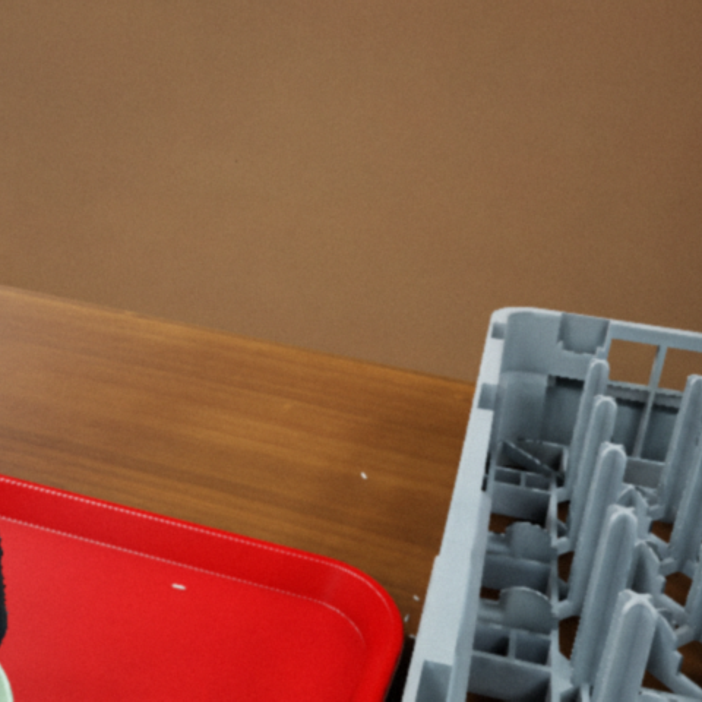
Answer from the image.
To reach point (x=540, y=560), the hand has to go right.
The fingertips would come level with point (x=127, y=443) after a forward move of 38.7 cm.
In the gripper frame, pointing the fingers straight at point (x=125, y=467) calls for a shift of 15.4 cm to the left and 14.1 cm down.
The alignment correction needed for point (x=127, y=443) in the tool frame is 16.0 cm to the left and 13.8 cm down.
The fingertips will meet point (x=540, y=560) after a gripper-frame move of 7.5 cm to the right, 15.2 cm down and 26.9 cm forward.
